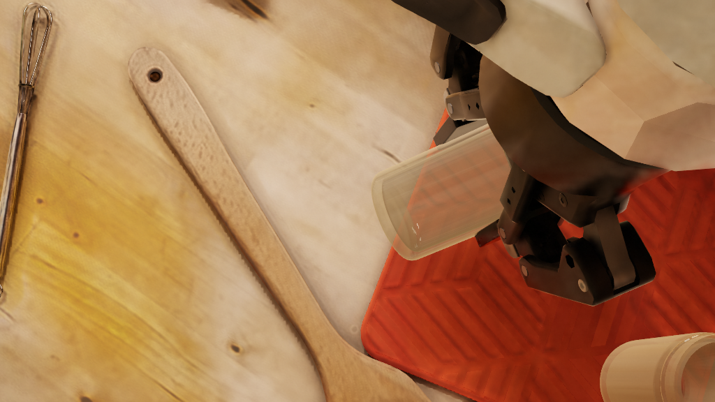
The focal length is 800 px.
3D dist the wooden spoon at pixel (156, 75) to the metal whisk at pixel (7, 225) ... 0.119 m
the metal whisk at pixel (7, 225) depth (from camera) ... 0.448 m
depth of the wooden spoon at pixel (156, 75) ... 0.468 m
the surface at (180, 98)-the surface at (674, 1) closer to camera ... The surface at (674, 1)
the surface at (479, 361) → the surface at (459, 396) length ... 0.022 m
